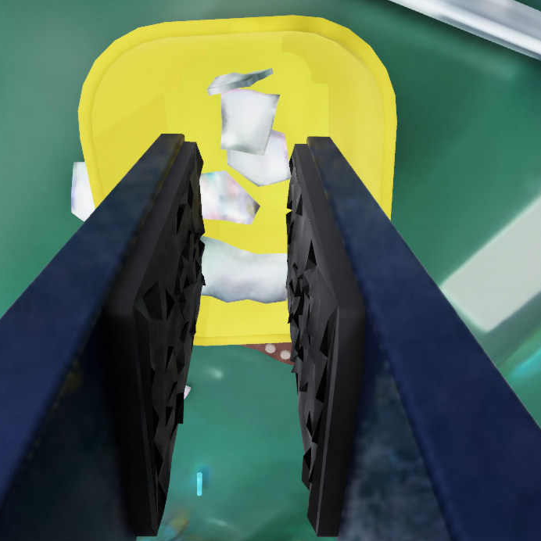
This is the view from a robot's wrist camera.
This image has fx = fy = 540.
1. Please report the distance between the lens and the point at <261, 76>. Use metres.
0.133 metres
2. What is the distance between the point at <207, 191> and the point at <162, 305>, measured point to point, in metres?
0.099 metres
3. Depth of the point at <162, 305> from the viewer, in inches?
2.0 inches
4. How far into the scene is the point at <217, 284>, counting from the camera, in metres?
0.090 metres
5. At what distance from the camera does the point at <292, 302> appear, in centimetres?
7.8 centimetres
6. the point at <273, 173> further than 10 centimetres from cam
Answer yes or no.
yes
